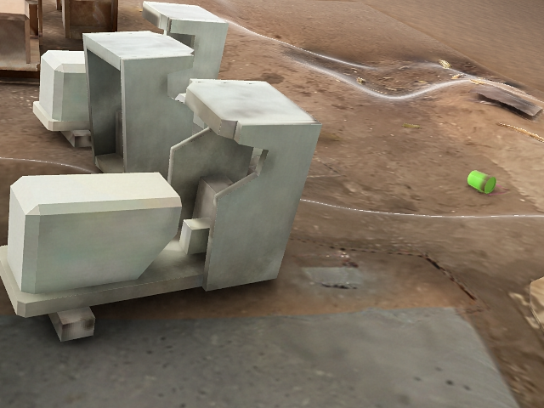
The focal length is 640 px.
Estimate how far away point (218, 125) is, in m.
0.513
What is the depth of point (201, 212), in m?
0.622
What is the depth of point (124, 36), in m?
0.735
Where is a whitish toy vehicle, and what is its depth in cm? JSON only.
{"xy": [202, 209], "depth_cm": 61.8}
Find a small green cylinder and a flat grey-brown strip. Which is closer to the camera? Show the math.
Small green cylinder: pixel (482, 185), depth ≈ 94.5 cm
Flat grey-brown strip: pixel (490, 90), depth ≈ 126.4 cm
Compare the depths: 94.5 < 126.4
Closer to the camera: small green cylinder
